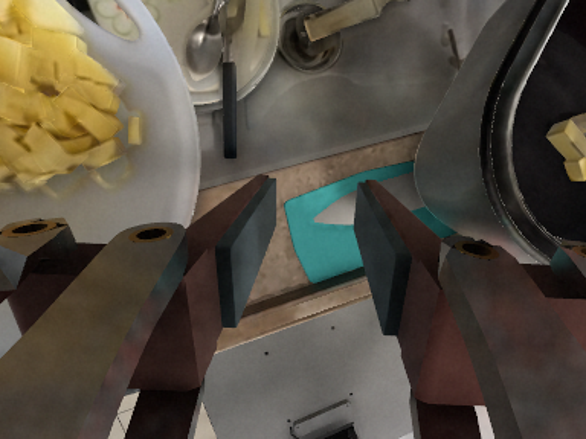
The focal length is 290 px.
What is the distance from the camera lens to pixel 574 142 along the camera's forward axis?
0.708 feet

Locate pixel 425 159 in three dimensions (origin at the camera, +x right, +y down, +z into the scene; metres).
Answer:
(0.102, -0.046, 0.210)

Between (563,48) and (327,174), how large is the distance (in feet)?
0.759

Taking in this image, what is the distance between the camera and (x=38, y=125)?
18.8 cm

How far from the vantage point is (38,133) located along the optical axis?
188 millimetres

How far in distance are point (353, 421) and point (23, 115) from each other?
3.126 ft

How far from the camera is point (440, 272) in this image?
0.132ft

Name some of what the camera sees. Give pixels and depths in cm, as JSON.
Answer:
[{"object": "potato cube", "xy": [576, 148], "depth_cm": 21.8}, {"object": "teal mat", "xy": [339, 253], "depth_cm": 25.5}, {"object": "black handled spoon", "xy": [199, 41], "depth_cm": 32.6}, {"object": "black handled utensil", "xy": [235, 25], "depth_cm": 31.8}, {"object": "beige utensil", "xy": [367, 9], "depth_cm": 36.4}]

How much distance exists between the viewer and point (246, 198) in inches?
3.15

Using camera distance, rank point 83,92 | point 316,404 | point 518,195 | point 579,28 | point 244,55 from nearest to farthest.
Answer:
point 518,195 < point 83,92 < point 579,28 < point 244,55 < point 316,404

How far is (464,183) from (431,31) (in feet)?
1.112

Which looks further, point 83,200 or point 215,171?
point 215,171

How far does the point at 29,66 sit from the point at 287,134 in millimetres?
241

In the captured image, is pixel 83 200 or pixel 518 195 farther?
pixel 83 200

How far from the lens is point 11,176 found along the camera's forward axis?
193mm

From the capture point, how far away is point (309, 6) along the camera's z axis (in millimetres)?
367

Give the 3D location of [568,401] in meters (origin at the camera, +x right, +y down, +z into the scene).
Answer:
(0.020, 0.013, 0.019)

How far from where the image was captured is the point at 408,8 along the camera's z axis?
375 mm
